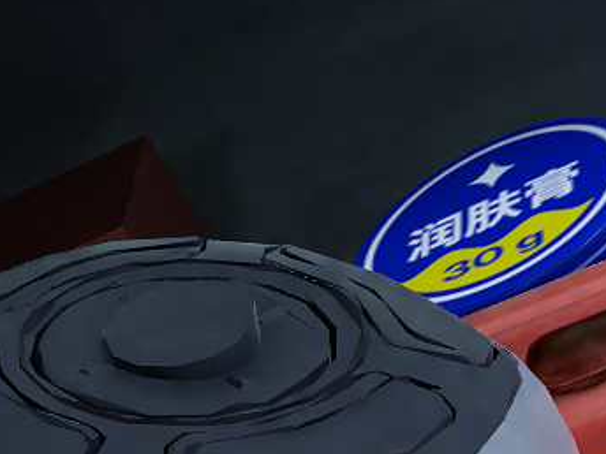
Input: In terms of depth, which comes first from the camera: pixel [393, 46] or pixel [243, 301]? Tell me briefly.
Output: Pixel [243, 301] sits closer.
Input: farther from camera: pixel [397, 423] or pixel [36, 57]? Tell me briefly.
Output: Pixel [36, 57] sits farther back.
Input: How far does pixel [245, 50] lie from the point of view of this shot? Tell me briefly.
Output: Estimated at 30.5 in.
Input: I'd like the distance from the camera to pixel [4, 171]. Tell me briefly.
Output: It's 31.2 in away.
Input: what's the real distance pixel [129, 106] to pixel [397, 423]
Tell me briefly.
Output: They're about 20.8 in apart.
Input: dist pixel [243, 301] to pixel [393, 46]? Tell me briefly.
Output: It comes to 17.6 in.
Input: Is pixel [129, 106] in excess of 60 in from the lens? (Y/N)
Output: N.
